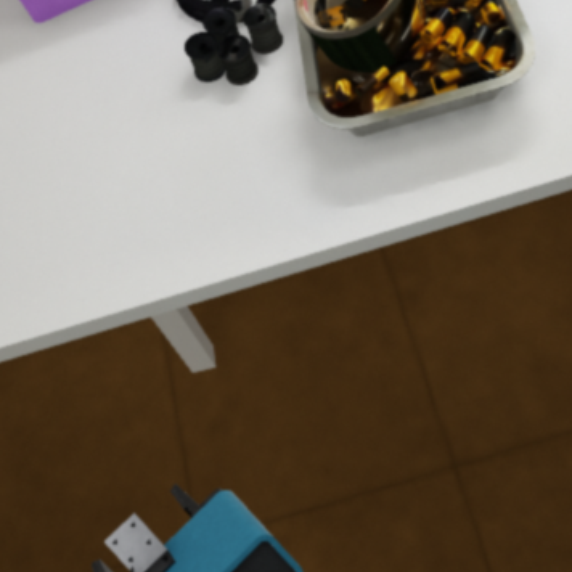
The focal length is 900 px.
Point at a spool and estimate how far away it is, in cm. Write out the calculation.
Position in the image: (204, 47)
Endpoints: (197, 33), (210, 81)
Apparent size = √((210 − 197)² + (81 − 33)²) = 50 px
Actual size ≈ 4.4 cm
Distance from the camera = focal length × actual size ÷ apparent size = 900 × 4.4 ÷ 50 = 79.2 cm
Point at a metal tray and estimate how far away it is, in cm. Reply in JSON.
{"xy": [370, 127], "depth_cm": 74.0}
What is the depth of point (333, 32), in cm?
69.9
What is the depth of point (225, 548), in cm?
58.5
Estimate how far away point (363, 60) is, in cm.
72.0
